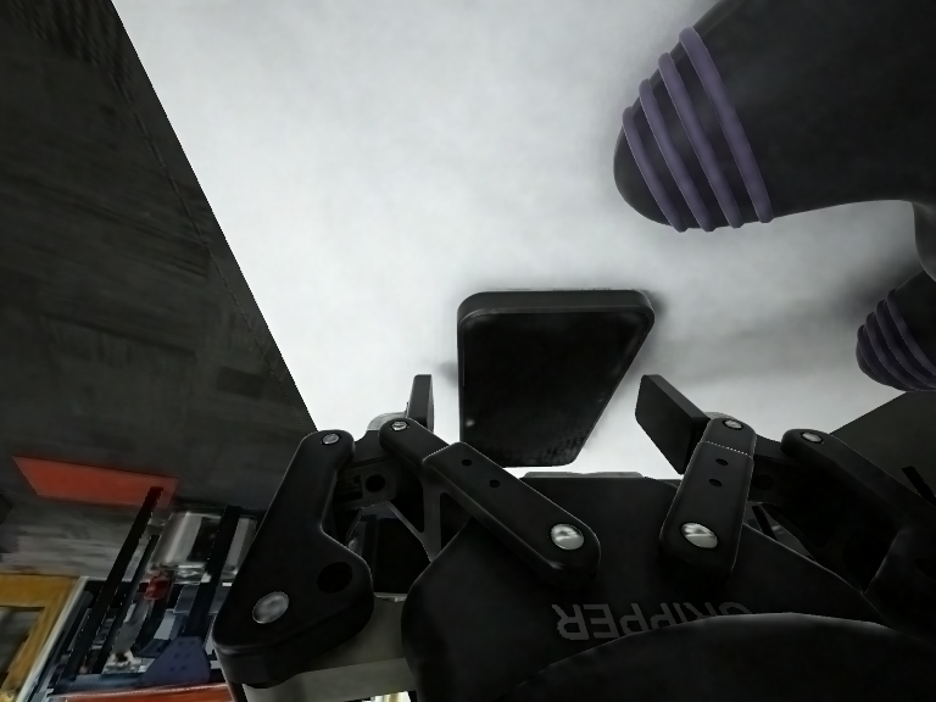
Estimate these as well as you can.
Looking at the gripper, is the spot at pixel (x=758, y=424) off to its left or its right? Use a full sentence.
To line up with the spot at pixel (x=758, y=424), the gripper must shift right.
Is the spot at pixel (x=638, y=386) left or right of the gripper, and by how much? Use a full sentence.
The lateral offset of the spot at pixel (x=638, y=386) from the gripper fingertips is 52 millimetres right.
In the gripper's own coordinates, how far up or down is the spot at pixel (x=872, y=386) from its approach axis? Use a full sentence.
The up/down offset of the spot at pixel (x=872, y=386) from the tool axis, in the gripper's frame, is 9 millimetres down.
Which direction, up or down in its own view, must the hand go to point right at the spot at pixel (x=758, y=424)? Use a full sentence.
As shown by the wrist cam, the gripper reaches the spot at pixel (x=758, y=424) in aim by moving down.
